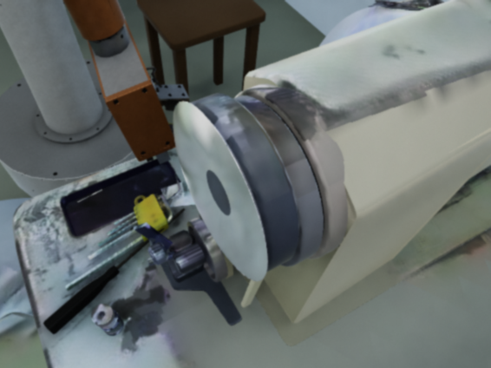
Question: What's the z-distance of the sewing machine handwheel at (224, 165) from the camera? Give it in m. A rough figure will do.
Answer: 0.21 metres

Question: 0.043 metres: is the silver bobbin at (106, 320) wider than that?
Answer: nope

